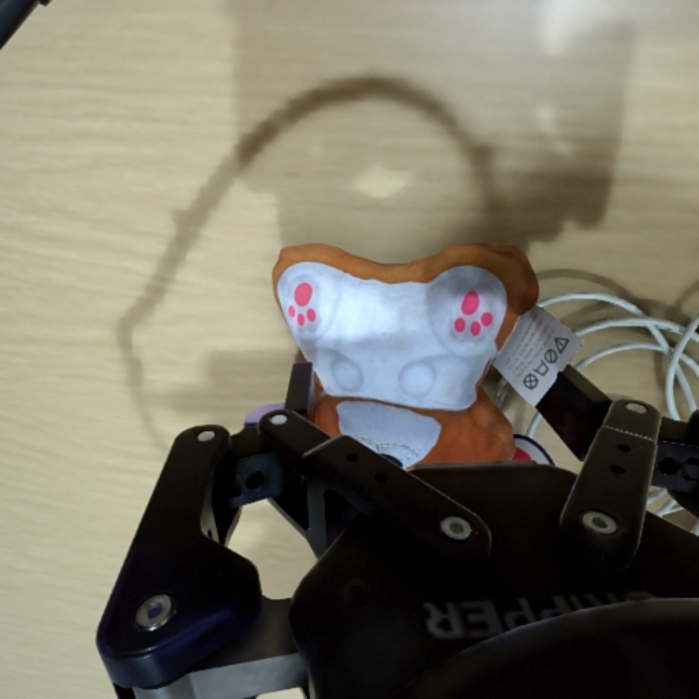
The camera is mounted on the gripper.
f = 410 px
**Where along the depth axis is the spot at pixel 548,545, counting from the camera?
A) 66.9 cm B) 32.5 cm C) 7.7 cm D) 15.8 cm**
C)

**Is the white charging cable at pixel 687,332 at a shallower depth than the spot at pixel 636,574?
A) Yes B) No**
B)

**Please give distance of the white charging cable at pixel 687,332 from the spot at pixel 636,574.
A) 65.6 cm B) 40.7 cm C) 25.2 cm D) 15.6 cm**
D)

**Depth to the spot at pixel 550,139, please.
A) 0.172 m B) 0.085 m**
A)

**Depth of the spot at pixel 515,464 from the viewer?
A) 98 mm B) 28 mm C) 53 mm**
A)

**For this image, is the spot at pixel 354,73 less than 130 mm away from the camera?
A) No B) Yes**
A)

